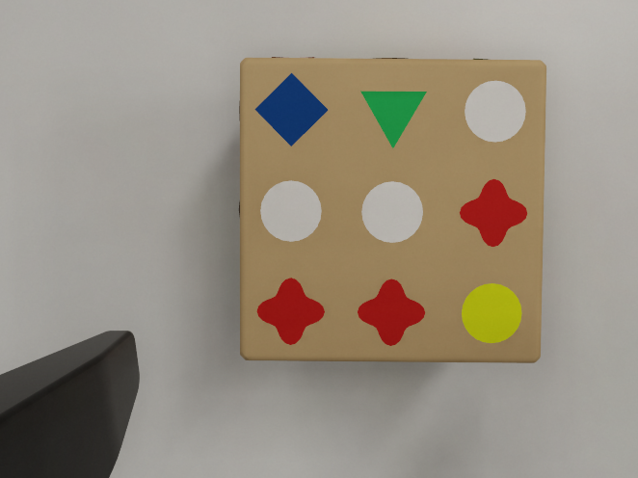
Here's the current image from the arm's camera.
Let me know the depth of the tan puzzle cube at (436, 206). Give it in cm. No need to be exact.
14 centimetres

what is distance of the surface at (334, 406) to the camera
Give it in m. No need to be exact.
0.20 metres

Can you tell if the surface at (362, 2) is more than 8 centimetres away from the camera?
yes

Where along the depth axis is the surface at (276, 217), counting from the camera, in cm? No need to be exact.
14 centimetres

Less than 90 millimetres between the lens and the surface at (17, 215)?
no

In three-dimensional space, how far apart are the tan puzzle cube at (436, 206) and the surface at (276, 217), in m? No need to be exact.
0.03 metres

